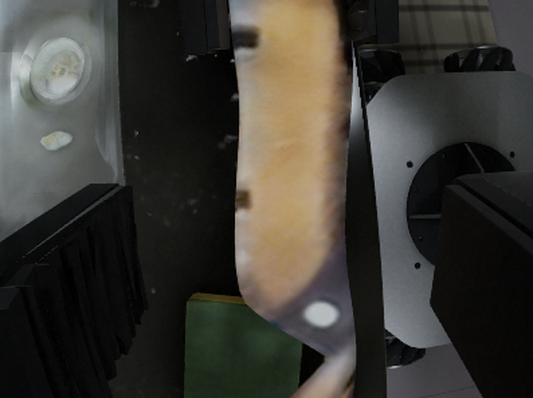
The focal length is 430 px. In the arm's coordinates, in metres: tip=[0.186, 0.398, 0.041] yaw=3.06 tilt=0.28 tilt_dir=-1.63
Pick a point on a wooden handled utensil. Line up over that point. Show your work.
Wooden handled utensil: pixel (301, 182)
Spot straight below the gripper: (287, 233)
Offset right in the image: about 0.005 m
Offset up in the image: about 0.013 m
Image right, in the arm's axes = (cos(yaw), sin(yaw)) = (cos(3.06), sin(3.06)) = (-0.997, 0.082)
Image up, in the arm's axes = (-sin(yaw), cos(yaw)) = (-0.082, -0.997)
Move = offset right * image right + offset up * image up = 0.005 * (-0.997, 0.082) + 0.013 * (-0.082, -0.997) = (-0.006, -0.013) m
Target = tip + move = (0.186, 0.398) + (-0.006, -0.013) = (0.180, 0.385) m
Distance to move = sqrt((-0.006)^2 + (-0.013)^2) = 0.014 m
Lined up to begin with (within 0.02 m)? 0.014 < 0.02, so yes
